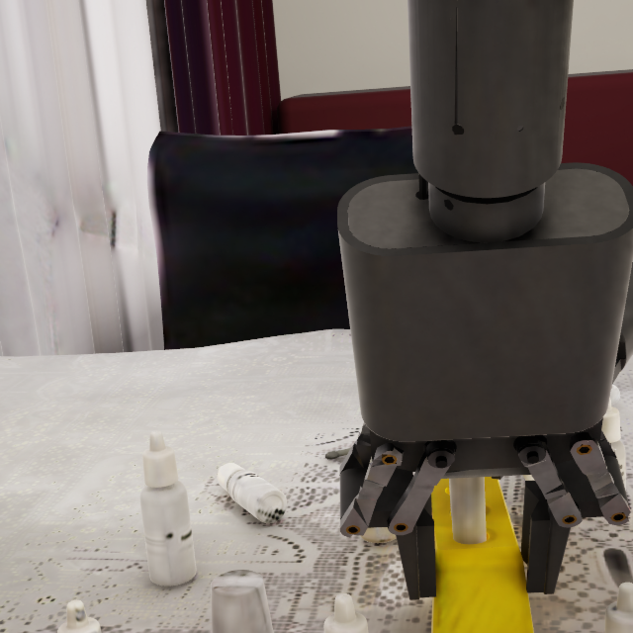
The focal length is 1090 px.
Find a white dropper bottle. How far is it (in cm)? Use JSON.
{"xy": [163, 544], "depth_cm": 58.4}
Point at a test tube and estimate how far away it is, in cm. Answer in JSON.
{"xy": [467, 504], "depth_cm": 49.6}
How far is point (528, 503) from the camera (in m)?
0.473
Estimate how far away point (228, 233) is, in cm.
118.1
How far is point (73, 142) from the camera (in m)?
1.909
